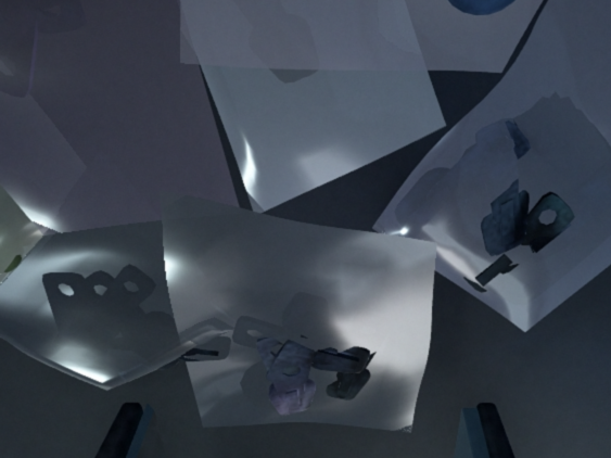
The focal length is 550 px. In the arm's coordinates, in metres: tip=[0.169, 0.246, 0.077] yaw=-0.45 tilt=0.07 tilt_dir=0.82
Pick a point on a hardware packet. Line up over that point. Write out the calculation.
Hardware packet: pixel (287, 294)
Spot straight below the gripper: (312, 398)
Gap right in the image: about -0.003 m
Gap up in the image: about 0.035 m
Image right, in the arm's axes = (cos(yaw), sin(yaw)) = (cos(-0.45), sin(-0.45)) = (0.900, -0.435)
Image up, in the arm's axes = (-sin(yaw), cos(yaw)) = (0.435, 0.900)
Move = gap right * image right + gap up * image up = -0.003 * (0.900, -0.435) + 0.035 * (0.435, 0.900) = (0.013, 0.033) m
Goal = tip + move = (0.169, 0.246) + (0.013, 0.033) = (0.182, 0.279) m
Length of the move = sqrt(0.013^2 + 0.033^2) = 0.035 m
Lined up already (within 0.02 m)? 0.035 >= 0.02, so no
